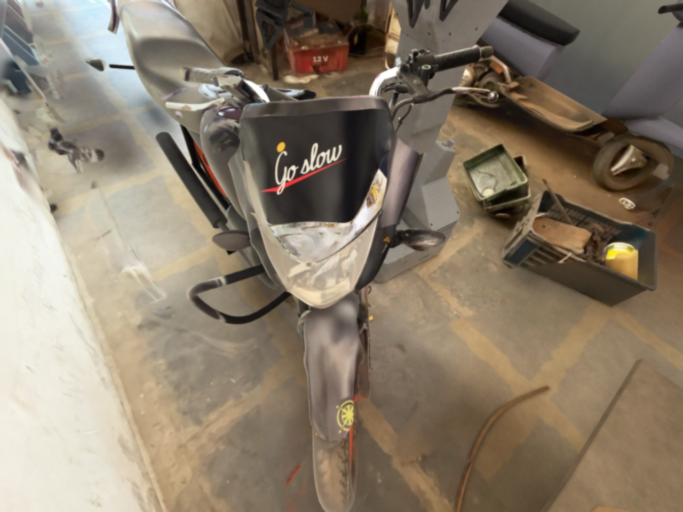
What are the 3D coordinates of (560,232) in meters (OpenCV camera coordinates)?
(1.270, -0.135, 1.710)

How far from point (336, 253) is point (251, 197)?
0.23 metres

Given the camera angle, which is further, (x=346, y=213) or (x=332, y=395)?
(x=332, y=395)

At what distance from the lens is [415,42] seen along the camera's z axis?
909 millimetres

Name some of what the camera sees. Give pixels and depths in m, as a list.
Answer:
- green tray [501,173]: 2.090 m
- glossy motorcycle accessory [404,238]: 0.687 m
- handlebar [413,74]: 0.640 m

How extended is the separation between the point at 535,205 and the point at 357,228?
171.0 cm

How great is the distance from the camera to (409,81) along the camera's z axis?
0.63 m

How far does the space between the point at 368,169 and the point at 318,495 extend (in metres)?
0.83

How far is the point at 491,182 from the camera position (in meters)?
2.05

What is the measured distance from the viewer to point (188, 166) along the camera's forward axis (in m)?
1.60

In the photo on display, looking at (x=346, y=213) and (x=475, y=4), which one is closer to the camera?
(x=346, y=213)

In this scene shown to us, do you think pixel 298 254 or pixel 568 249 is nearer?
pixel 298 254

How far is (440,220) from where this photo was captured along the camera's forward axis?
4.932 ft

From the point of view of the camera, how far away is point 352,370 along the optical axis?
29.60 inches

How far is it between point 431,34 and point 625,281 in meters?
1.61

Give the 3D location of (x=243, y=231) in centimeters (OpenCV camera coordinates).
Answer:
(-24.4, -6.0, 73.0)

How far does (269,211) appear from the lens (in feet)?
1.80

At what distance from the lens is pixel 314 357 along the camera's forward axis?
78.0 centimetres
